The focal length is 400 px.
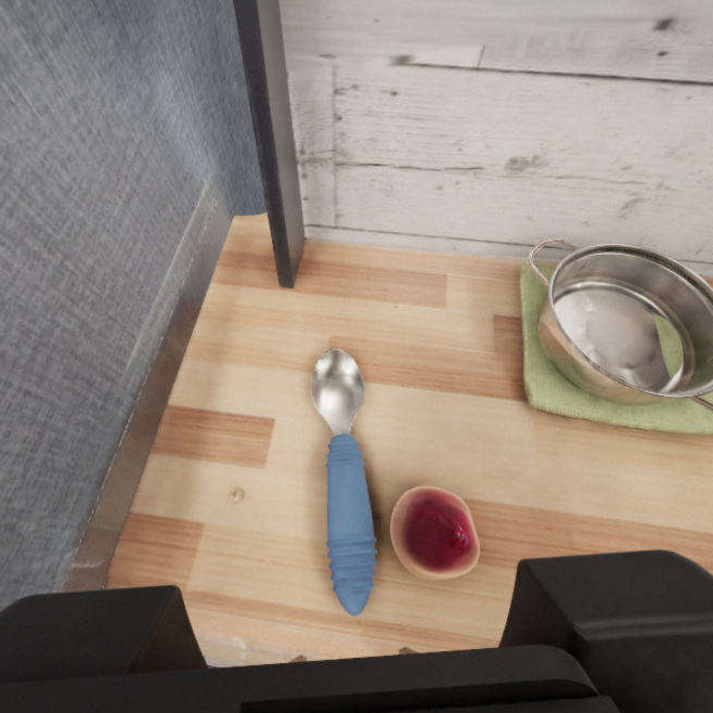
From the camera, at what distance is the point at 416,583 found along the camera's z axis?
19.4cm

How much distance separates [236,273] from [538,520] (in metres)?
0.241

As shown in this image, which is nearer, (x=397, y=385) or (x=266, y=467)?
(x=266, y=467)

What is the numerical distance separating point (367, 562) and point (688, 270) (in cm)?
24.4

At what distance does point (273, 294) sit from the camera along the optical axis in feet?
0.899

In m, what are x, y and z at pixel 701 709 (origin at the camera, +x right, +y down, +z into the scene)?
(0.033, 0.034, 0.040)

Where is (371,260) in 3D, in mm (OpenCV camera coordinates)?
(10, -69, 290)

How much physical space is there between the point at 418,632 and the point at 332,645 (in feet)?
0.134

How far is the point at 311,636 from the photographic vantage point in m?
0.182

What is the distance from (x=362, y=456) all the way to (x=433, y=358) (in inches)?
3.06

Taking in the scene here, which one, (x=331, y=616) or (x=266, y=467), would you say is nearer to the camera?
(x=331, y=616)

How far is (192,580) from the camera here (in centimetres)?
19.1

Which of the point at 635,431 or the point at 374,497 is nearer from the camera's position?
the point at 374,497

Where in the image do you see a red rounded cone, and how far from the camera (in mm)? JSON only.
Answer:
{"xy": [432, 522], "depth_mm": 171}

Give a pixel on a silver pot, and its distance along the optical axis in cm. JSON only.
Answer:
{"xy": [616, 339], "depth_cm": 25.3}

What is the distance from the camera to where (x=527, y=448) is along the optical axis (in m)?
0.228

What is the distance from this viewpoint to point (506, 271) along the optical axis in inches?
11.34

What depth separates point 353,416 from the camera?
9.00 inches

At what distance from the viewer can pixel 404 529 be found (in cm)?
18.3

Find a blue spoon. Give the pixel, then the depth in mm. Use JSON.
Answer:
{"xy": [347, 469], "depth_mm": 203}
